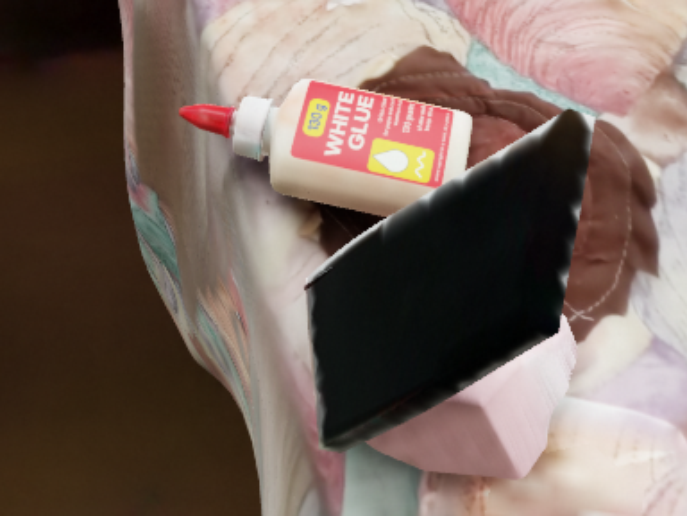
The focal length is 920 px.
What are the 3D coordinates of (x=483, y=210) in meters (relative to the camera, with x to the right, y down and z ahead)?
(0.047, -0.016, 0.310)

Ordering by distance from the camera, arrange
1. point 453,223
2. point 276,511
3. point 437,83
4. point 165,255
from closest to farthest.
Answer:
point 453,223, point 276,511, point 437,83, point 165,255

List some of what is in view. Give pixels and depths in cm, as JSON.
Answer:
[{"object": "thin rectangular panel", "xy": [480, 264], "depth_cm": 30.5}, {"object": "white glue bottle", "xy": [351, 149], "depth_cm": 42.4}]

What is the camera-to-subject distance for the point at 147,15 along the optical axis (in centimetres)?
54.7

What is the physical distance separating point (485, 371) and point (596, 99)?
254 mm

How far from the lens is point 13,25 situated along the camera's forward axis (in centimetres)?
129.5

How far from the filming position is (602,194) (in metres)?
0.479

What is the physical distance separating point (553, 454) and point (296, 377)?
0.125 meters

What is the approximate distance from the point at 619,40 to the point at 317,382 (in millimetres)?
273

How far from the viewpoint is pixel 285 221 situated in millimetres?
447

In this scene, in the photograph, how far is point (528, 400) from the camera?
0.395m

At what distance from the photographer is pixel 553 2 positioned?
52.5 centimetres

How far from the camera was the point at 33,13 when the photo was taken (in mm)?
1307

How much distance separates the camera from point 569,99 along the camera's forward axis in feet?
1.657

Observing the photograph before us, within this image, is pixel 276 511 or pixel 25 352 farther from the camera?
pixel 25 352

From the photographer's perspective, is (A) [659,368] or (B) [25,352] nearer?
(A) [659,368]

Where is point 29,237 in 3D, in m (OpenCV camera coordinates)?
(-0.408, -0.027, 1.186)

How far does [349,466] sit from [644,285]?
0.579 ft
